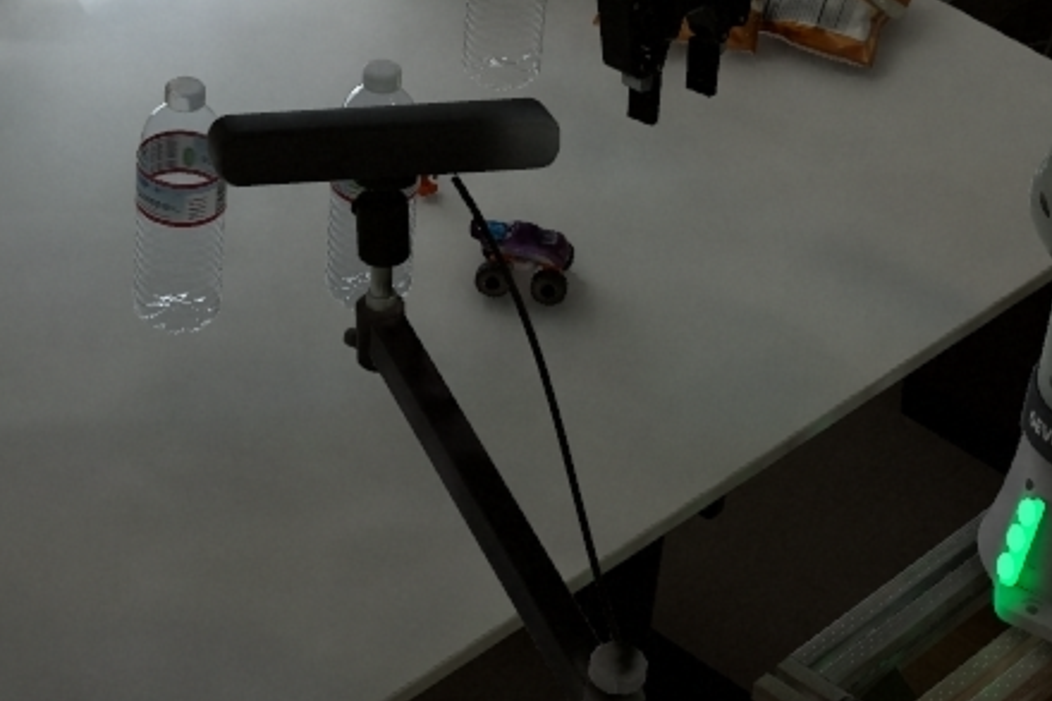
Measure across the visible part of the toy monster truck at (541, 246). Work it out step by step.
Real span ≈ 4.3 cm
Endpoints: (513, 267), (561, 232)
Apparent span = √((561 − 513)² + (267 − 232)²) = 59 px
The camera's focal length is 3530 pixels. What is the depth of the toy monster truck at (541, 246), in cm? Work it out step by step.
Depth = focal length × real span / apparent span = 3530 × 4.3 / 59 = 257.3 cm
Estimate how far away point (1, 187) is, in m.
2.635
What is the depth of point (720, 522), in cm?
352.2
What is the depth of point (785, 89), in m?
2.821
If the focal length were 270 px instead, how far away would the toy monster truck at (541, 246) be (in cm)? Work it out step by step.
Depth = focal length × real span / apparent span = 270 × 4.3 / 59 = 19.7 cm
